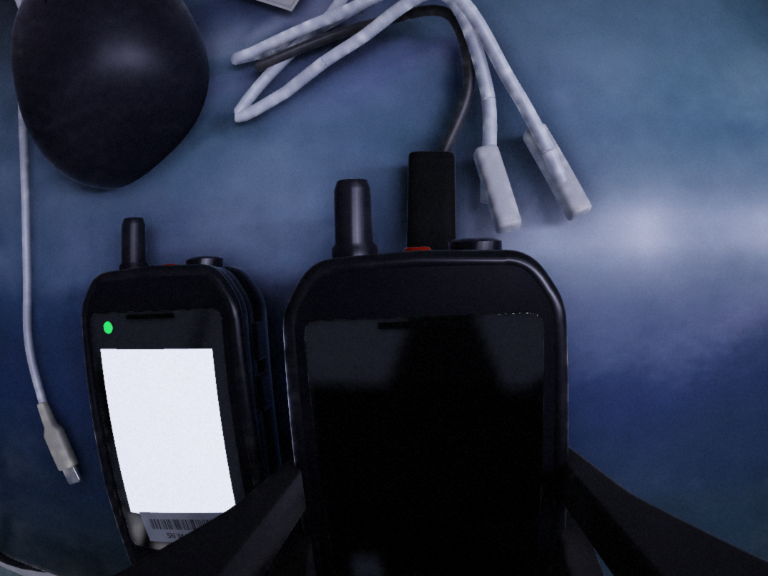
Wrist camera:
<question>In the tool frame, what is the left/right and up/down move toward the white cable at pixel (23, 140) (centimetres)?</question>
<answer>16.4 centimetres left, then 8.2 centimetres up</answer>
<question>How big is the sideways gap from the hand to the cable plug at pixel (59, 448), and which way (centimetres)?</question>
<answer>14.2 centimetres left</answer>
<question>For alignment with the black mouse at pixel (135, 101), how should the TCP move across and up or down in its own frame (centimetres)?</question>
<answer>8.7 centimetres left, then 8.7 centimetres up</answer>
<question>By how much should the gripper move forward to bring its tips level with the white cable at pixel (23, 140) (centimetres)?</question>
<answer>~6.6 centimetres</answer>
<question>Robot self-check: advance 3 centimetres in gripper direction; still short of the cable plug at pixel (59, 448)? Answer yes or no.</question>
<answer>no</answer>
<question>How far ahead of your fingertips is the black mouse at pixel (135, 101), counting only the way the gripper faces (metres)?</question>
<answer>~0.044 metres</answer>
